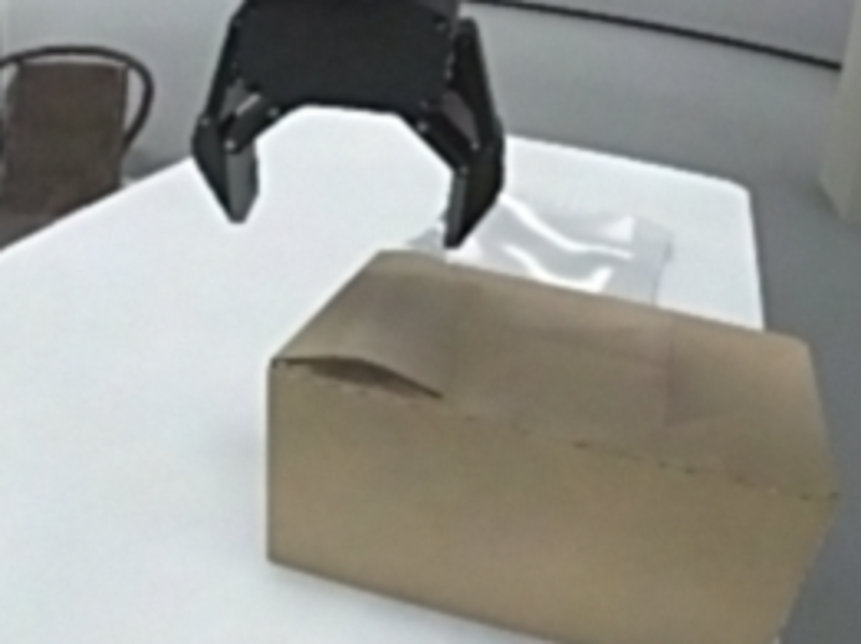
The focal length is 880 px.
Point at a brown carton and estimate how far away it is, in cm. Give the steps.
Position in the image: (563, 533)
Endpoints: (266, 397), (827, 526)
Span in pixels = sqrt((827 - 266)**2 + (526 - 397)**2) = 576 px
Physical span ~ 21.8 cm
Distance = focal length * physical span / span in pixels = 880 * 21.8 / 576 = 33.3 cm
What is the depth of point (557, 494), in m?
0.320
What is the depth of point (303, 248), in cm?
71.5
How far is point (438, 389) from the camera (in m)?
0.326
